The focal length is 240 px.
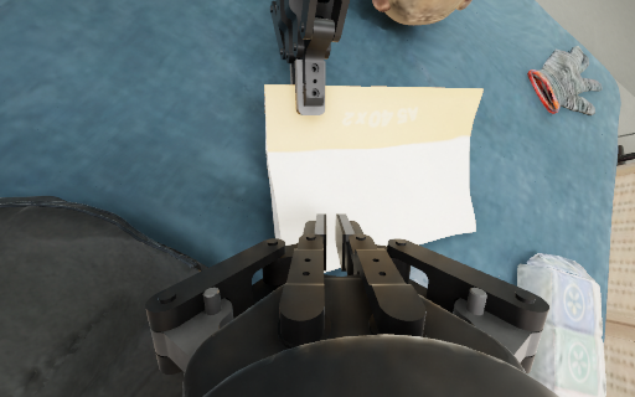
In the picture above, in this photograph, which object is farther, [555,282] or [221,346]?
[555,282]

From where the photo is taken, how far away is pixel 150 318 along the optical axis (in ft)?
0.24

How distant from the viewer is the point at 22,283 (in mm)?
130

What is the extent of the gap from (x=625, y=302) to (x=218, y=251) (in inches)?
40.88

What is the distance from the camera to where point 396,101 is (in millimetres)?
216

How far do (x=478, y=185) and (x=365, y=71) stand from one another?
0.20m

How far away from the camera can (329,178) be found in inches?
8.14

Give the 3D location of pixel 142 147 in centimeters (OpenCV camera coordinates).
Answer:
(-14.3, -4.2, 19.9)

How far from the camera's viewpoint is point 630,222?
2.234 ft

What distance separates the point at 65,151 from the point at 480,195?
16.11 inches

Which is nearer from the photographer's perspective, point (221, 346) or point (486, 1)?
point (221, 346)

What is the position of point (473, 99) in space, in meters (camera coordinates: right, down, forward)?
(0.155, -0.098, 0.244)

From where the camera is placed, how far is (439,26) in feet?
1.12

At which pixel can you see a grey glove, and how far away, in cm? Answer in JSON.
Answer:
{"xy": [551, 89], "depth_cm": 36.6}

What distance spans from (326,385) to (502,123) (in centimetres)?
42.5

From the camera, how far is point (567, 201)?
352mm

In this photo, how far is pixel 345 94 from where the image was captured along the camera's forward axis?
0.653 ft
